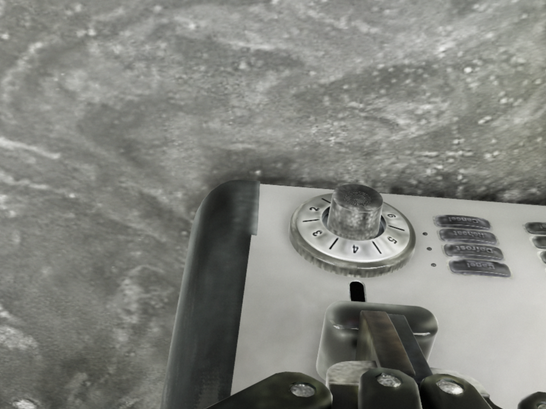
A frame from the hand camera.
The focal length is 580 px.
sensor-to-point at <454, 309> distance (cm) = 21
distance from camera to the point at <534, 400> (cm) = 12
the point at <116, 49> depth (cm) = 26
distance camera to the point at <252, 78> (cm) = 26
